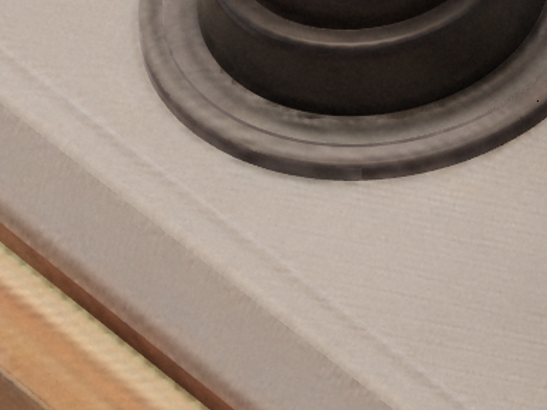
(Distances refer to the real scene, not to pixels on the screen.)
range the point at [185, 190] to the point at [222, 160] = 0.2 in.
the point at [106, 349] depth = 22.7 in.
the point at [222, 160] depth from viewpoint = 22.7 in.
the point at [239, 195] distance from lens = 22.5 in.
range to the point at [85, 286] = 22.7 in.
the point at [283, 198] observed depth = 22.5 in.
